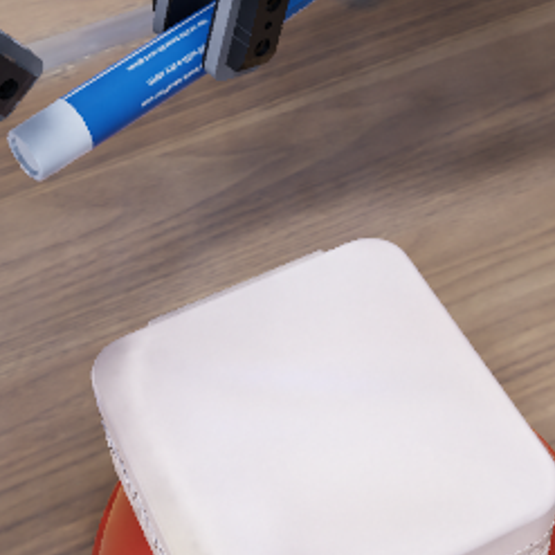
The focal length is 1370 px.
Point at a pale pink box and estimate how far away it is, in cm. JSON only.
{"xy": [367, 542], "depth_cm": 33.4}
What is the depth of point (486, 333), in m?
0.498
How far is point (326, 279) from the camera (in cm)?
39.0
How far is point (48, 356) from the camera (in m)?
0.507
